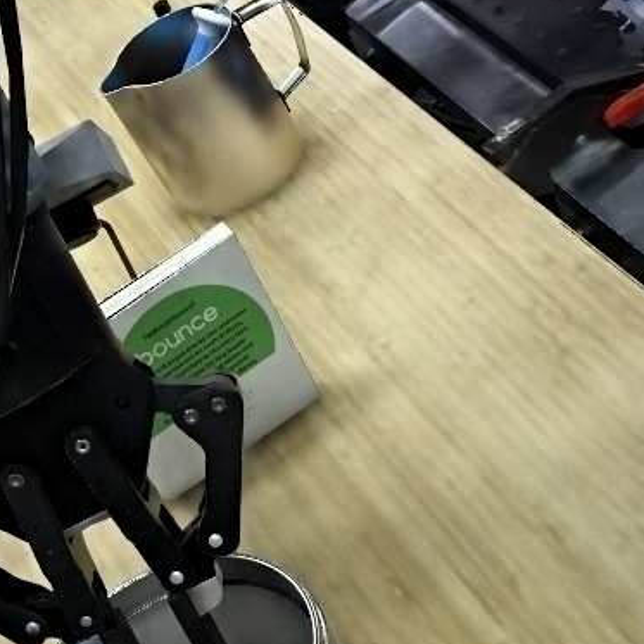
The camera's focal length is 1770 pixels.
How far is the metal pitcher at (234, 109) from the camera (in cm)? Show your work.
Physical size ≈ 11.0 cm
Endpoints: (171, 12), (282, 182)
Size in the image = sqrt((282 - 171)^2 + (182 - 12)^2) = 203 px
Depth = focal length * physical size / size in the image = 1770 * 11.0 / 203 = 95.9 cm
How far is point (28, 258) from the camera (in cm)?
56.1
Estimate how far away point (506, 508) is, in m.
0.727
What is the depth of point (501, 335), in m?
0.798
